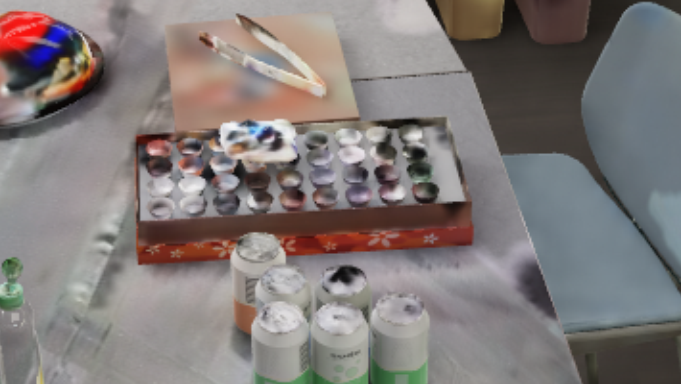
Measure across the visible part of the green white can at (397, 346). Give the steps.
Real span ≈ 6.5 cm
Endpoints: (370, 346), (427, 346)
Apparent span = 427 - 370 = 57 px
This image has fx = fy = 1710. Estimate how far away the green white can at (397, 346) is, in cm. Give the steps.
Depth = focal length * real span / apparent span = 1710 * 6.5 / 57 = 195.0 cm
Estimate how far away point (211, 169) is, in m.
2.307
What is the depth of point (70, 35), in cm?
259.8
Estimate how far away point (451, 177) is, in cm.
225.7
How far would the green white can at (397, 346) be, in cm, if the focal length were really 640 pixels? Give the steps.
Depth = focal length * real span / apparent span = 640 * 6.5 / 57 = 73.0 cm
